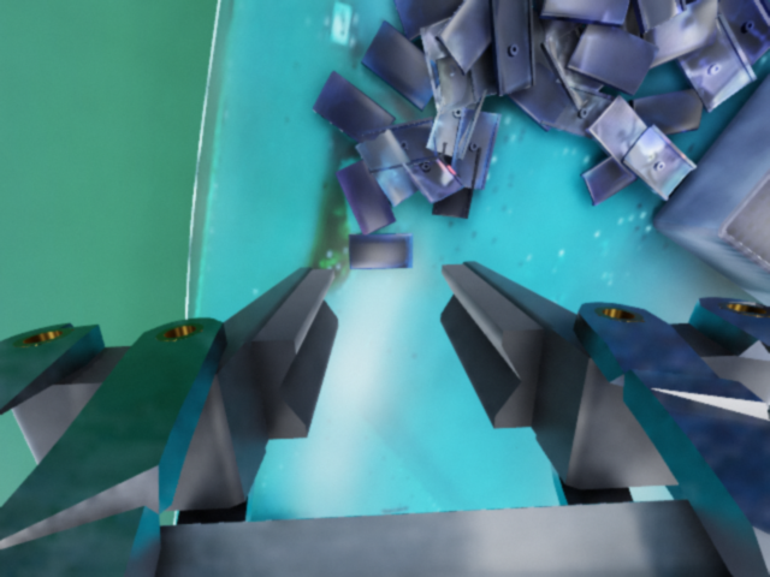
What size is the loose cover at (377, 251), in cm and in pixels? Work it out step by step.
True size ≈ 2.7 cm
Opposite edges: (348, 251), (412, 251)
Size in pixels = 412 − 348 = 64 px
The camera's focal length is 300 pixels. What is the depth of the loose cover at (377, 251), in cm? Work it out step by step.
Distance = focal length × true size / size in pixels = 300 × 2.7 / 64 = 12.7 cm
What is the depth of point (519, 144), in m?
0.123
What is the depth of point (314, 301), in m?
0.073
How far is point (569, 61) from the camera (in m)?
0.109
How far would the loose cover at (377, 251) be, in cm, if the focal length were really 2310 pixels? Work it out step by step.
Distance = focal length × true size / size in pixels = 2310 × 2.7 / 64 = 97.5 cm
